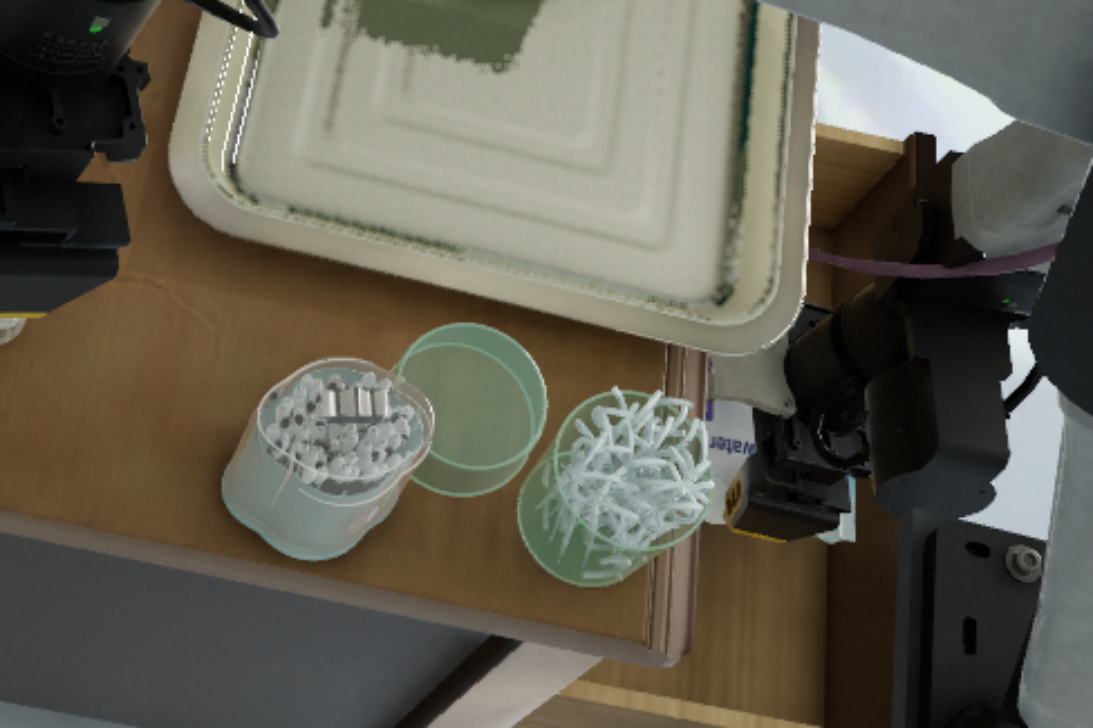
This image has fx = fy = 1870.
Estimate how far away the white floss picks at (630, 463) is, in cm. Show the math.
Actual size ≈ 5.3 cm
Edge pixels: (573, 443), (707, 490)
Size in pixels = sqrt((707 - 573)^2 + (490 - 443)^2) = 142 px
Depth = focal length * actual size / size in pixels = 1870 * 5.3 / 142 = 69.8 cm
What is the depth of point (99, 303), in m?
0.735
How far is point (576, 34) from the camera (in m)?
0.829
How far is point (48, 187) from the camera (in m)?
0.552
